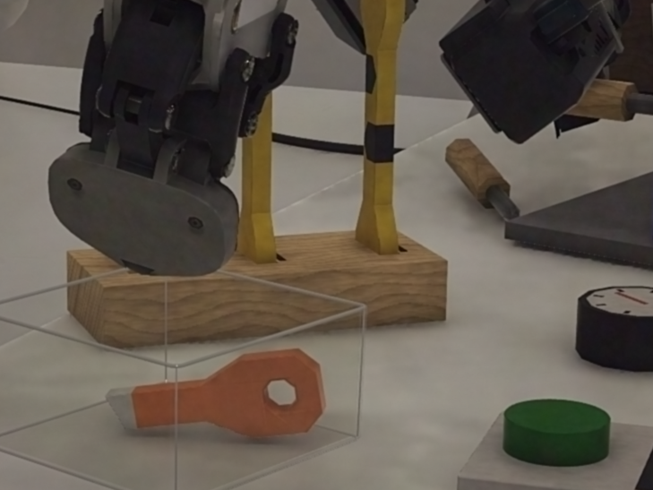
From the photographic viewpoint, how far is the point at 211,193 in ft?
2.146

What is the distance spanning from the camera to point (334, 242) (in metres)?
0.854

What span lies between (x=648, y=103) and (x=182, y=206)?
0.332 metres

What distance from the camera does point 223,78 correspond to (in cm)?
64.2

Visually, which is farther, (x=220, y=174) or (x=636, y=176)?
(x=636, y=176)

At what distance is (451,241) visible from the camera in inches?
37.86

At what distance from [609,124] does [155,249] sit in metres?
0.609

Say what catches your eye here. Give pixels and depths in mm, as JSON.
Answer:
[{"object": "black-banded bar", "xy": [379, 180], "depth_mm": 836}, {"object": "clear container", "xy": [151, 428], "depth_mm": 631}]

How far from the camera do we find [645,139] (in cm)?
119.9

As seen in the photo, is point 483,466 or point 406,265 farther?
point 406,265

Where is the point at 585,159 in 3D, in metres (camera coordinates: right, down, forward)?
(0.136, -0.045, 1.144)

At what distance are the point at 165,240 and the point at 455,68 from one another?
110mm

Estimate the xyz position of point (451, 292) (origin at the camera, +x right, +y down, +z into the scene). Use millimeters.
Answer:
(50, 19, 878)

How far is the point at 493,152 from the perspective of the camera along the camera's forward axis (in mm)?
1155

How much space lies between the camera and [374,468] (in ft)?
2.209

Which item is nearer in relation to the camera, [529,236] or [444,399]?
[444,399]

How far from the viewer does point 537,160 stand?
1.137 metres

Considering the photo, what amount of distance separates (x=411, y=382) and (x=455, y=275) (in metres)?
0.151
